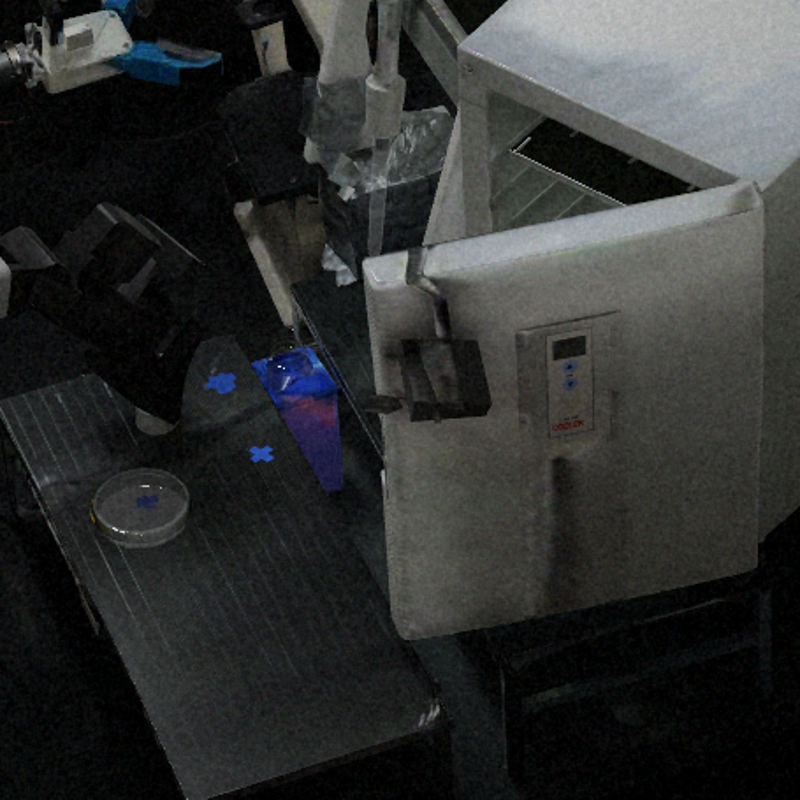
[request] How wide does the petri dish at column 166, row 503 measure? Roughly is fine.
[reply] 0.1m
